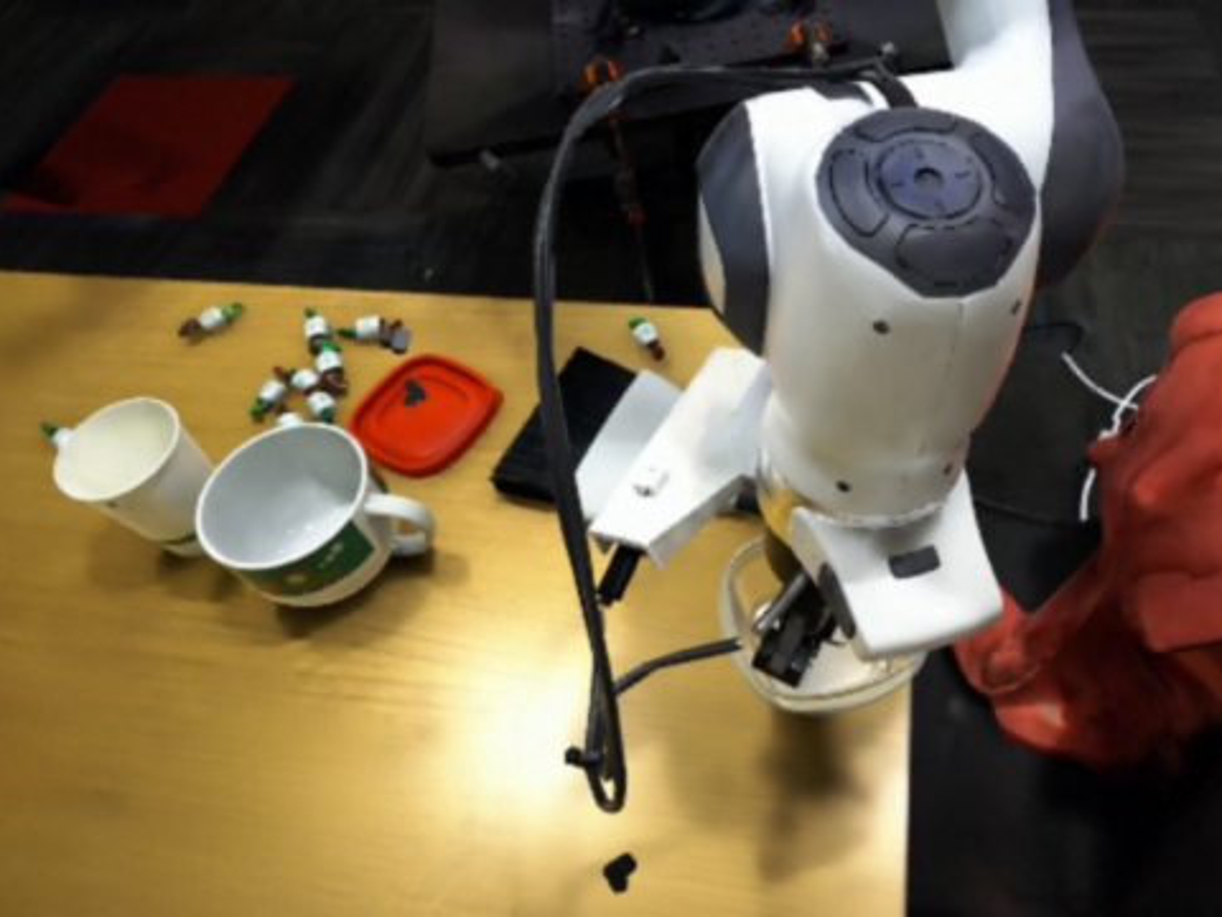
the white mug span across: 13.5 centimeters
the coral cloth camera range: 71.4 centimeters
